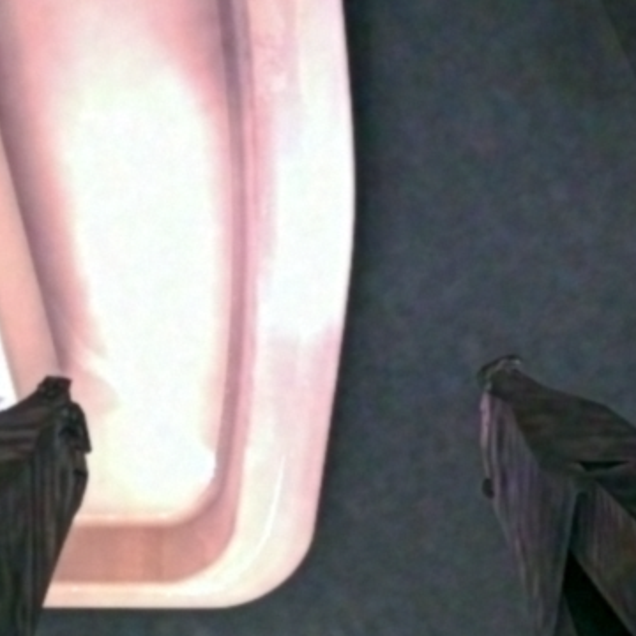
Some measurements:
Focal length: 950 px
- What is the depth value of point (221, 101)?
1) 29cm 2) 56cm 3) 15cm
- 3
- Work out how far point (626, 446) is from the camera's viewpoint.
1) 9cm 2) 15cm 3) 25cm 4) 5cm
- 1
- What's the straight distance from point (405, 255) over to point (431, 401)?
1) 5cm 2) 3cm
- 2
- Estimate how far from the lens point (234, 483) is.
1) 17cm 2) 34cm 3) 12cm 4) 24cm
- 1
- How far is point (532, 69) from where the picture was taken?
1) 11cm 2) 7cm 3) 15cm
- 3
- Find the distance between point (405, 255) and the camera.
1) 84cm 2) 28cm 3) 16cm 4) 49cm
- 3
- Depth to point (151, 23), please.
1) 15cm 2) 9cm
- 1
